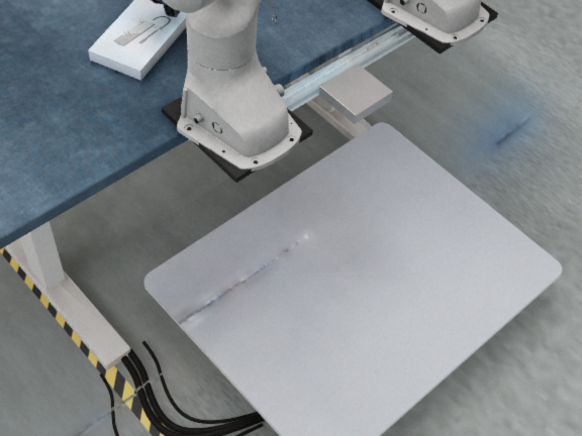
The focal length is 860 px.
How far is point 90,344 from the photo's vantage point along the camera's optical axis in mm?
1994

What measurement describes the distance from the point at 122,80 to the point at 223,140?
0.246 meters

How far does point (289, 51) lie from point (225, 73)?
0.279 meters

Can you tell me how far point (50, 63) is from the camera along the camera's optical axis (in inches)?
61.41

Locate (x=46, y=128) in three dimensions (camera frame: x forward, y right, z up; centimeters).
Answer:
(146.6, -41.4, 15.2)

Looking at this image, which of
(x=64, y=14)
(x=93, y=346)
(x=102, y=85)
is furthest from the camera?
(x=93, y=346)

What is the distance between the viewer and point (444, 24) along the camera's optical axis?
1633mm

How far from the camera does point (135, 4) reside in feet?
5.351

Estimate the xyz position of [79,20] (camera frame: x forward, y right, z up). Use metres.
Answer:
(1.632, -0.400, 0.373)

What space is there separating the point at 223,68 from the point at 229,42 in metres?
0.052

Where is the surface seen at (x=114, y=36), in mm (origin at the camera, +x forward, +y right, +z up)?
(1575, -321, 331)

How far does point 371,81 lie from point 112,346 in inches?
34.28

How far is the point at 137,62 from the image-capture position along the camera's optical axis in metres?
1.539

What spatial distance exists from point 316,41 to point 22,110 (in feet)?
1.812

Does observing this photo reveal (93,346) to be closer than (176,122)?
No

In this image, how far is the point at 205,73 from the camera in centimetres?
137.5

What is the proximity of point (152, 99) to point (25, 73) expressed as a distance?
0.234 m

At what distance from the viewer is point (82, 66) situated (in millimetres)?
1560

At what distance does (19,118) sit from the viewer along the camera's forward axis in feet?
4.842

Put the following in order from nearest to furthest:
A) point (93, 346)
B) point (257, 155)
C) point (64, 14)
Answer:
point (257, 155), point (64, 14), point (93, 346)

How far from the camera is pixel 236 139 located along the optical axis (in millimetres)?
1411

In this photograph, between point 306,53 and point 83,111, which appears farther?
point 306,53

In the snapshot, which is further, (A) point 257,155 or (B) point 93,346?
(B) point 93,346
